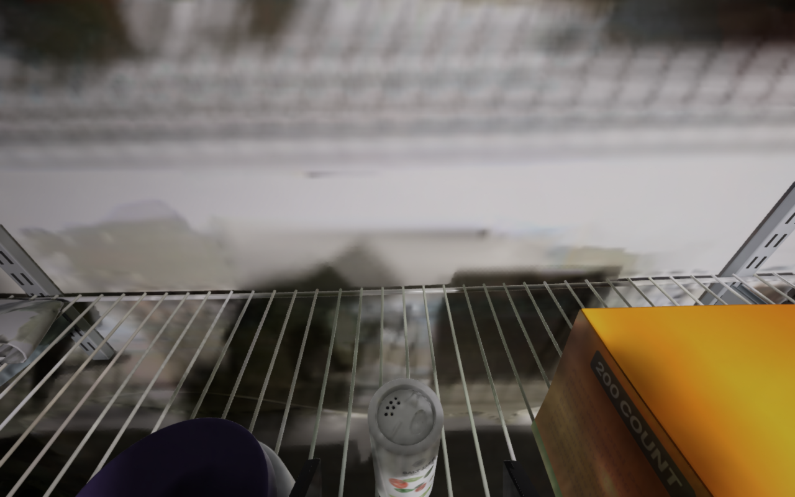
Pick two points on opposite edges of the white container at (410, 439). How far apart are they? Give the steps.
Actual size ≈ 3.7 cm
Edges: (370, 437), (440, 437)
Size in pixels = 440 - 370 = 70 px
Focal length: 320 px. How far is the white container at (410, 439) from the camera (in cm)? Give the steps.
Depth = focal length × actual size / size in pixels = 320 × 3.7 / 70 = 16.9 cm
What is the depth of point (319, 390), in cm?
55.6
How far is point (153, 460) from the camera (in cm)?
15.6
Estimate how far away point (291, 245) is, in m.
0.365
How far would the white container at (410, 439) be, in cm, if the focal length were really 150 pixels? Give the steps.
Depth = focal length × actual size / size in pixels = 150 × 3.7 / 70 = 7.9 cm
